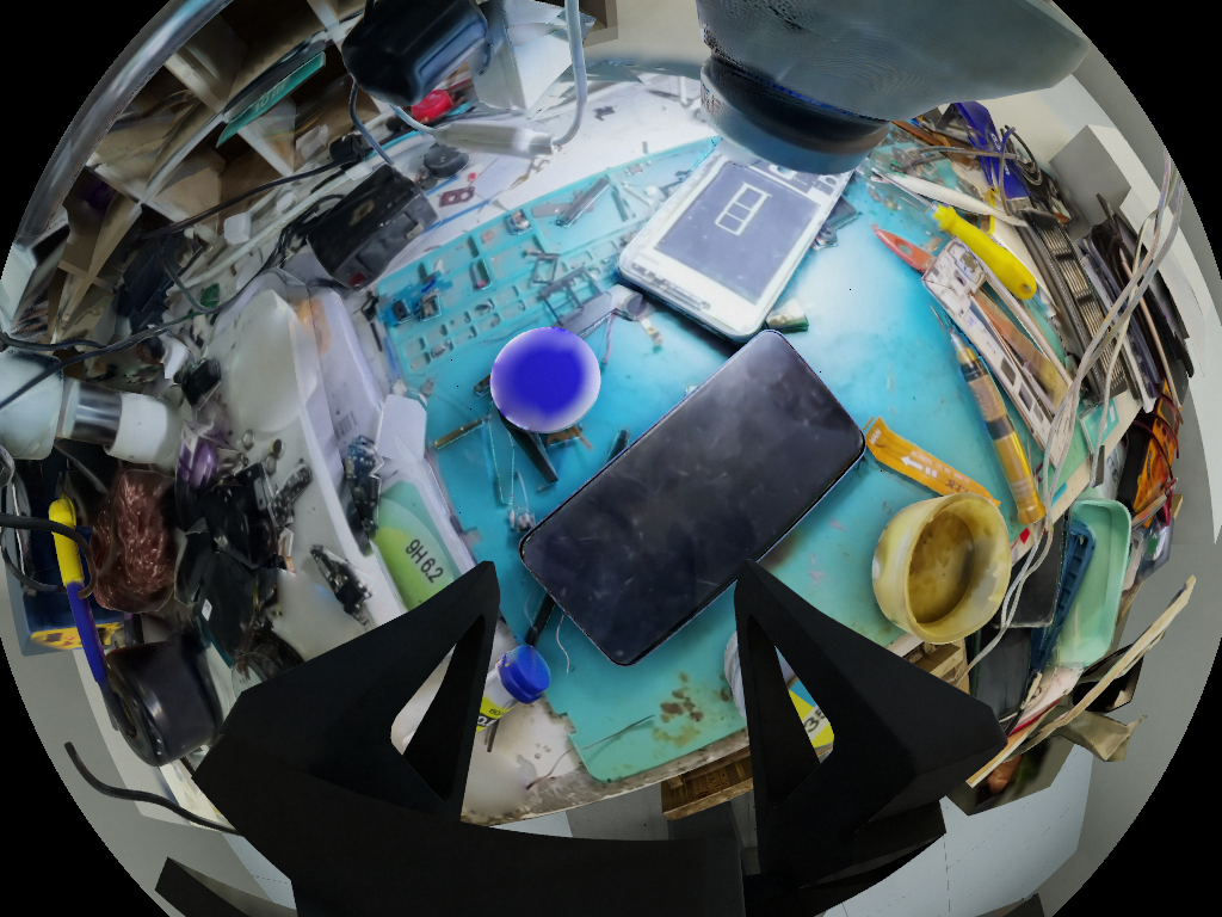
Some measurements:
Question: Which of these two is further from the camera: the mint green tray, the yellow tub located at (x=949, y=574)?
A) the mint green tray
B) the yellow tub
Answer: A)

Question: width check, the blue round cap located at (x=543, y=361) vs 0.037 metres: is it wider
A) No
B) Yes
Answer: B)

